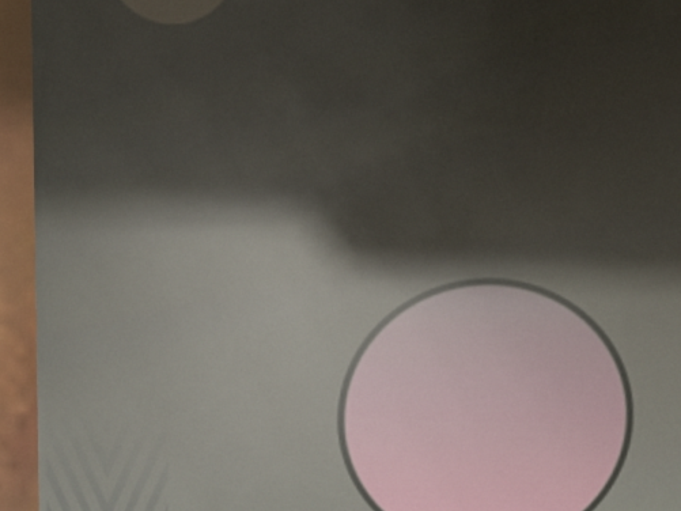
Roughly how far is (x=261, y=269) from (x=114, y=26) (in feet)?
0.116

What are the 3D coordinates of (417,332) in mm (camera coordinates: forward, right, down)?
(210, 10, 10)

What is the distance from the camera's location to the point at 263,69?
201 millimetres

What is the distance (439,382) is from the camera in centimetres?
21.1

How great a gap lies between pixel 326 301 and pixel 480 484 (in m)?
0.032

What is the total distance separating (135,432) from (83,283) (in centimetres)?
2.1

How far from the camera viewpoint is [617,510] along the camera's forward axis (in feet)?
0.708

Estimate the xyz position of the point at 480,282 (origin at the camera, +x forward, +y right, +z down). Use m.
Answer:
(0.208, 0.018, 0.003)

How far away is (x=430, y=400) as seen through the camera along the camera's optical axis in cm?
21.2

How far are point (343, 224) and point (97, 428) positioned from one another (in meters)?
0.042

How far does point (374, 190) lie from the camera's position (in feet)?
0.672

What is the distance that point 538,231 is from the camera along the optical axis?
0.206 metres

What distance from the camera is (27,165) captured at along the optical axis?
23.1cm

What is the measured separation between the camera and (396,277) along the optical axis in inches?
8.18

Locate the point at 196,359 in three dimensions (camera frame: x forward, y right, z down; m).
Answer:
(0.210, -0.019, 0.013)

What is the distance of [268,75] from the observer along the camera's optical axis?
20.1 centimetres

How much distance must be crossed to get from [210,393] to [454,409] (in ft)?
0.104
